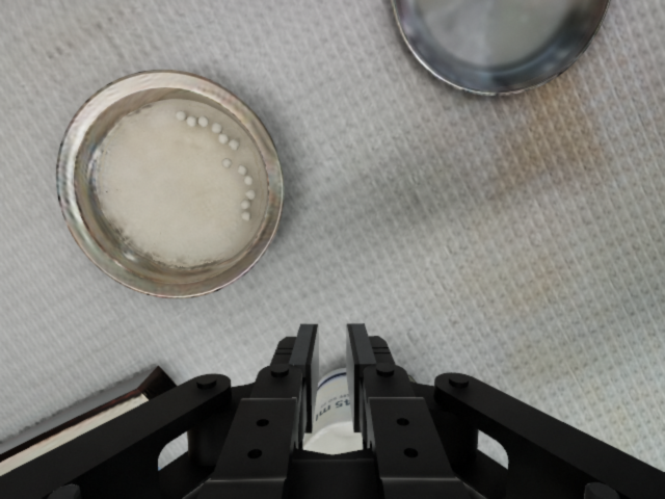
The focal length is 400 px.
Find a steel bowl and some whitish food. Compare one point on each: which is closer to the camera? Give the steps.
Steel bowl: at (198, 92), depth: about 23.1 cm
Whitish food: at (179, 189), depth: about 25.5 cm
Comparison: 23.1 < 25.5
Closer to the camera: steel bowl
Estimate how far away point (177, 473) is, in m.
0.098
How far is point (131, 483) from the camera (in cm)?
8.0
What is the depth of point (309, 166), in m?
0.275
